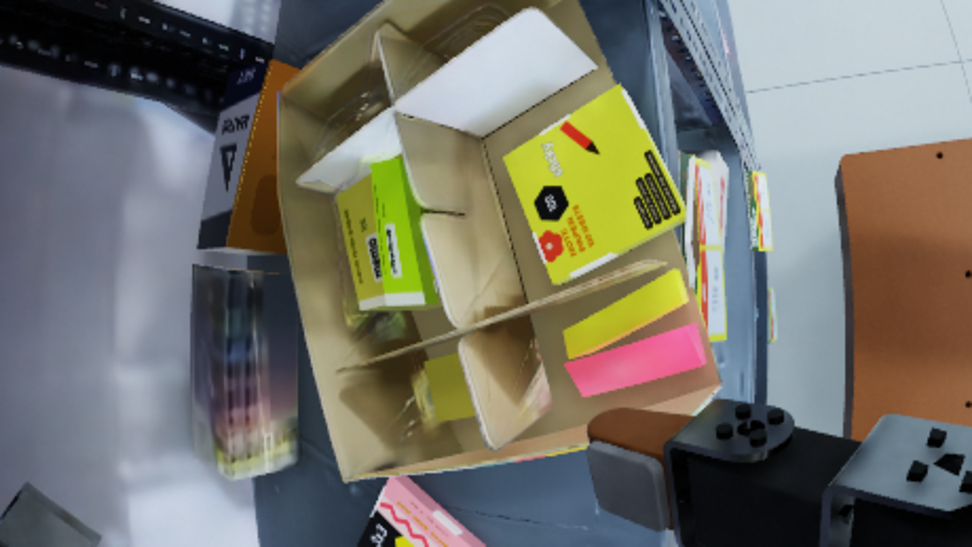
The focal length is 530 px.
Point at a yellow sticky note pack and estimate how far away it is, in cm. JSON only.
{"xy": [569, 189], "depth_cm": 27.3}
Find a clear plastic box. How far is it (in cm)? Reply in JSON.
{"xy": [244, 324], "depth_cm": 36.1}
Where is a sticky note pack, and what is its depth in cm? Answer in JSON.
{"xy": [394, 537], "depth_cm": 31.1}
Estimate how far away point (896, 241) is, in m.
0.586
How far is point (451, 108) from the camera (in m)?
0.284
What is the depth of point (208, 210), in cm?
40.1
